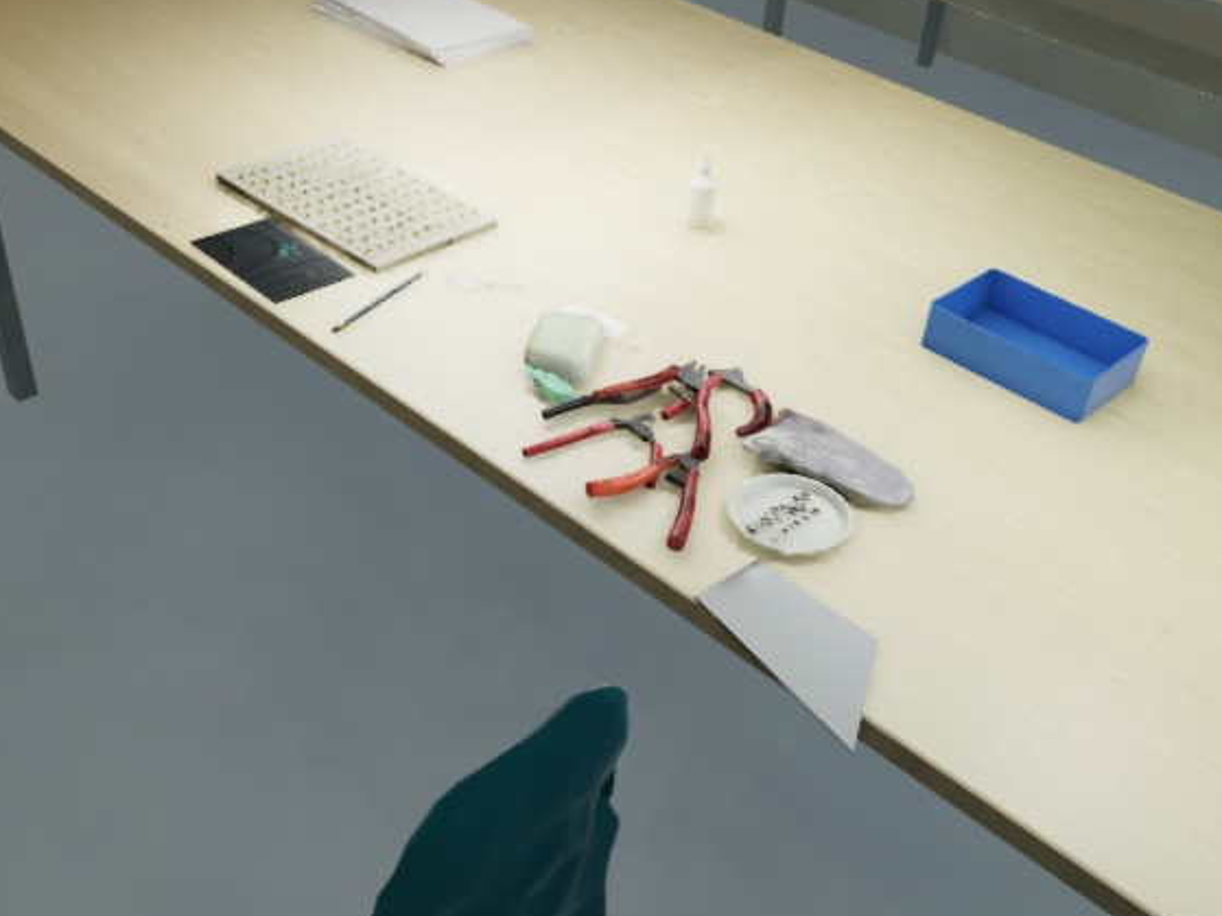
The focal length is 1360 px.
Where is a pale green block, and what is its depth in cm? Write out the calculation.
Position in the image: (556, 335)
Opposite edges: (533, 329), (596, 354)
Apparent size = sqrt((596 - 533)^2 + (354 - 329)^2) = 68 px
Actual size: about 7.4 cm
Depth = focal length * actual size / apparent size = 1360 * 7.4 / 68 = 148.0 cm
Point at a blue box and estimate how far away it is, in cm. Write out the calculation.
Position in the image: (1043, 329)
Opposite edges: (936, 299), (1125, 387)
Apparent size = sqrt((1125 - 936)^2 + (387 - 299)^2) = 208 px
Actual size: about 23.3 cm
Depth = focal length * actual size / apparent size = 1360 * 23.3 / 208 = 152.3 cm
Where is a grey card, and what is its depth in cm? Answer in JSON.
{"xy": [820, 639], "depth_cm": 116.9}
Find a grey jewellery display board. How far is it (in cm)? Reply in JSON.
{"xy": [381, 261], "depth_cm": 159.2}
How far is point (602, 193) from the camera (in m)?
1.811
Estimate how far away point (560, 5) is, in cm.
237.2
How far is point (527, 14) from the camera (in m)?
2.322
